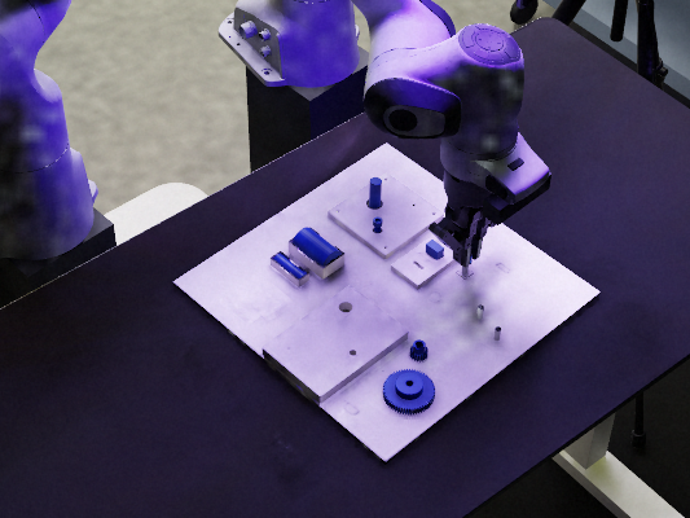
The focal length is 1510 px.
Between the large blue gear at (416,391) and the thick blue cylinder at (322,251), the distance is 24 cm.
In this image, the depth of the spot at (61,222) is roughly 193 cm.
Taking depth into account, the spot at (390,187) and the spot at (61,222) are 44 cm apart.
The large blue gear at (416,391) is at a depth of 177 cm.
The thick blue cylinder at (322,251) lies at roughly 191 cm from the camera.
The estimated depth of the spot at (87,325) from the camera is 187 cm.
